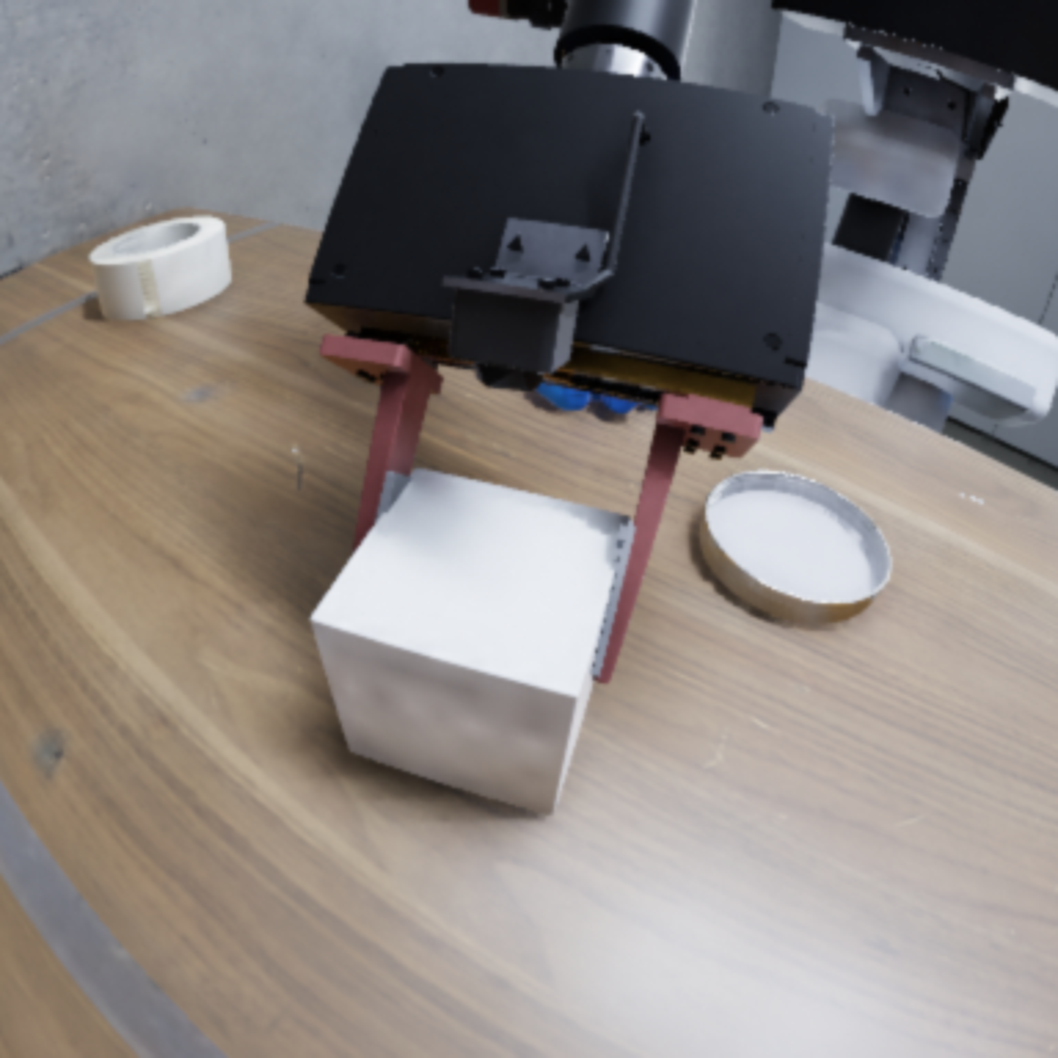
Input: Checking: how far is the white box seen at (486, 624) from my camera right now? I need it in centimetres. Roughly is fine. Number only.
Output: 16
Input: Checking: how far is the round lid from my camera right now? I need it in centimetres. Roughly is fine. Number only.
Output: 29
Input: Width across the white box seen at (486, 624), please. I need it in centimetres. Roughly is fine. Number only.
Output: 7
